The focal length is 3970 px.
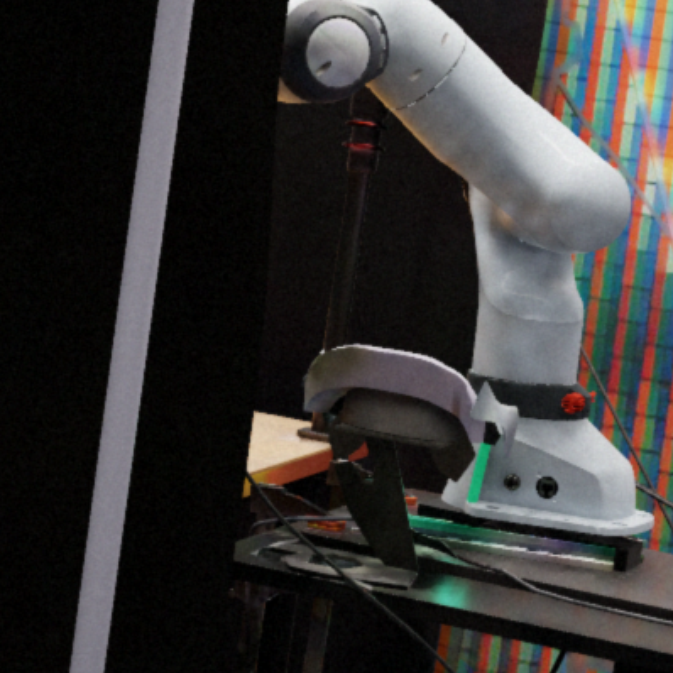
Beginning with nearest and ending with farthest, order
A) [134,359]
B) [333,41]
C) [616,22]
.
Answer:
[134,359] → [333,41] → [616,22]

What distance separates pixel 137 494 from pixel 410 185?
1390mm

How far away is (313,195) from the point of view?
16.128 ft

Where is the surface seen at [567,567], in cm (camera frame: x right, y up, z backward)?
(23.8, -23.8, -410.2)

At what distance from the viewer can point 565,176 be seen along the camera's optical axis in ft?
13.238

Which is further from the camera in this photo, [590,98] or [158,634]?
[590,98]

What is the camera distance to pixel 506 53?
15.973 ft

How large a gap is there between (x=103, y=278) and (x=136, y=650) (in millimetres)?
340

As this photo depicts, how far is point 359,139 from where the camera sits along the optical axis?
4.612 meters

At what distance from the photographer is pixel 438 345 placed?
4.925 m

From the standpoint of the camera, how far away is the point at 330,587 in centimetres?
392.0

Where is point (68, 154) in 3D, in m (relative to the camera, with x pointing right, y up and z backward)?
(-0.240, 0.163, -3.550)

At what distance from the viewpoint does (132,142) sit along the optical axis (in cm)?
354.2

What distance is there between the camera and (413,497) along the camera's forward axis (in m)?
4.327

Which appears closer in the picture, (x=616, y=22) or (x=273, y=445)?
(x=273, y=445)

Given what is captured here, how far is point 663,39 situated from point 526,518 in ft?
3.230

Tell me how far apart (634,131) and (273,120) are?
1436mm
